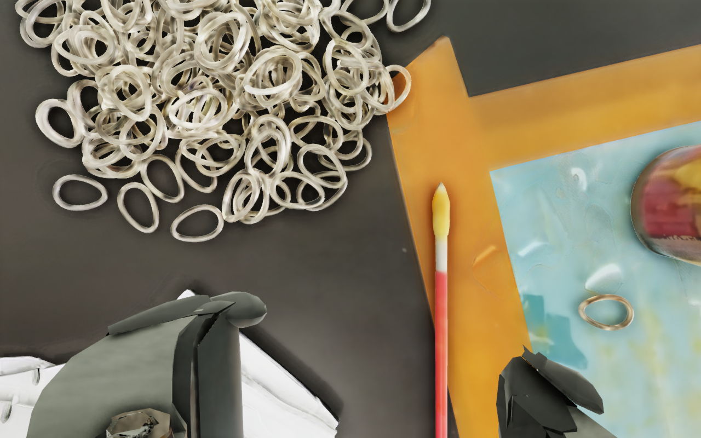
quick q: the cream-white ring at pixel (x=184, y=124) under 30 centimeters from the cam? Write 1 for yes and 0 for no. 1
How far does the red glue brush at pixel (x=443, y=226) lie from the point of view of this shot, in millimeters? 203 millimeters
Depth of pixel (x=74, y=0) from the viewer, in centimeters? 20.0 centimeters
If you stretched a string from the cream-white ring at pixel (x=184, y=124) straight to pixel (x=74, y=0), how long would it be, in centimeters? 9.2 centimeters
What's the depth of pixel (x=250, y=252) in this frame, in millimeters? 212 millimeters
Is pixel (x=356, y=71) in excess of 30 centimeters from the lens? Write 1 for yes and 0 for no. 0
